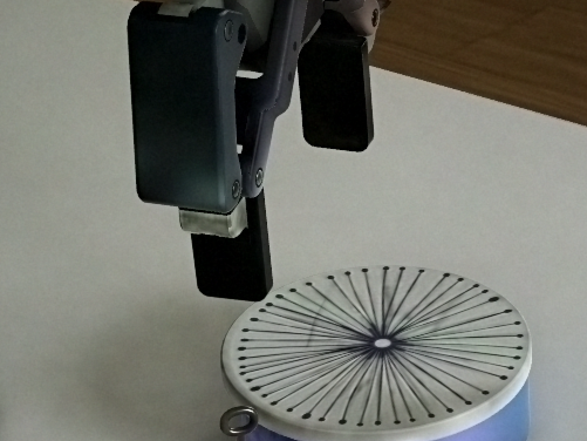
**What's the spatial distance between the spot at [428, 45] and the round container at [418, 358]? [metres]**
1.88 m

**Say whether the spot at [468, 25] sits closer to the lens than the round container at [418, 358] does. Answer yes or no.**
No

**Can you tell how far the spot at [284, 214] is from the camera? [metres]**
1.23 m

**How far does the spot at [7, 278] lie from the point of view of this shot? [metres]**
1.20 m

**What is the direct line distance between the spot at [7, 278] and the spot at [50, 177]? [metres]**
0.07 m

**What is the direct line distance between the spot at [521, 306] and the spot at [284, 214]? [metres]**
0.11 m

